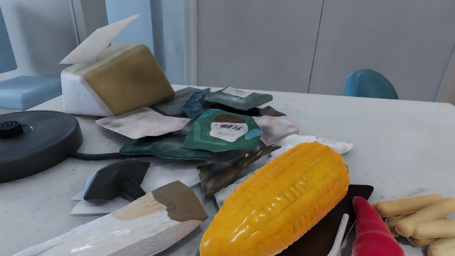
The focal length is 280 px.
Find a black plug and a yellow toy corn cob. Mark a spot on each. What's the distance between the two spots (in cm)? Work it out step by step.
Black plug: pixel (104, 187), depth ≈ 19.4 cm
Yellow toy corn cob: pixel (316, 172), depth ≈ 16.5 cm
Offset in the image plane ≈ 13.7 cm
Depth offset = 19.4 − 16.5 = 2.9 cm
Total distance = √(offset in the image plane² + depth offset²) = √(13.7² + 2.9²) = 14.0 cm
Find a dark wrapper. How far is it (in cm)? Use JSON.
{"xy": [214, 174], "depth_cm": 22.1}
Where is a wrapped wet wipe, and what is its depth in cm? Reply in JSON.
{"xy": [137, 236], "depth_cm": 14.8}
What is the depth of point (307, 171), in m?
0.165
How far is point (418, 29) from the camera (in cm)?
95.3
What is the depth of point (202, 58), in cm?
117.0
